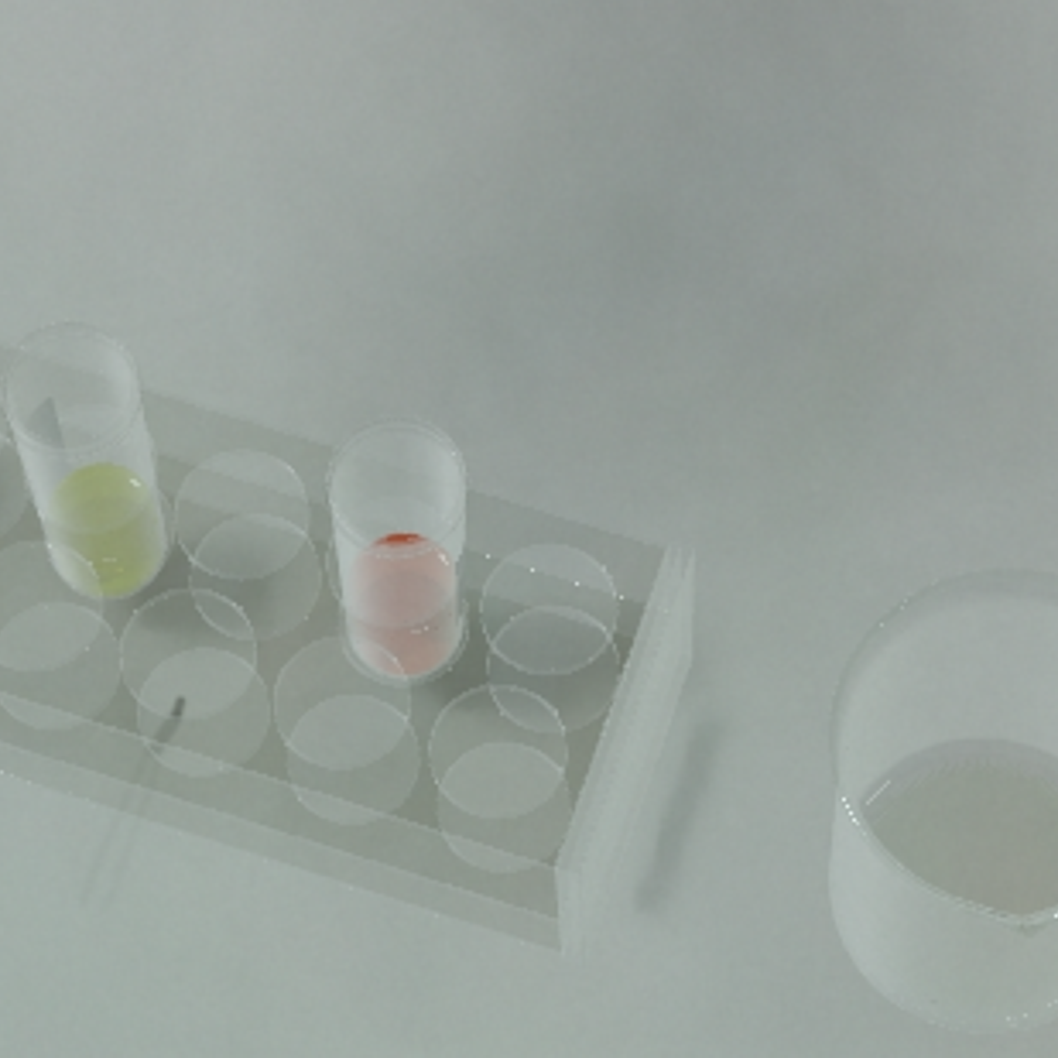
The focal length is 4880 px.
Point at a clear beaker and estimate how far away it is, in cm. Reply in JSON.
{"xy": [1028, 871], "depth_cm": 113.9}
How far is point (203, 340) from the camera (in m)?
1.203
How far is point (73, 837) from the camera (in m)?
1.155
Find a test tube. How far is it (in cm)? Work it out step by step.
Location: (83, 477)
Edge pixels: (13, 433), (142, 417)
Span in pixels = √((142 − 13)² + (433 − 417)²) = 130 px
Physical span ≈ 2.9 cm
Depth = focal length × physical span / span in pixels = 4880 × 2.9 / 130 = 108.9 cm
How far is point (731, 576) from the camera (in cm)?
117.4
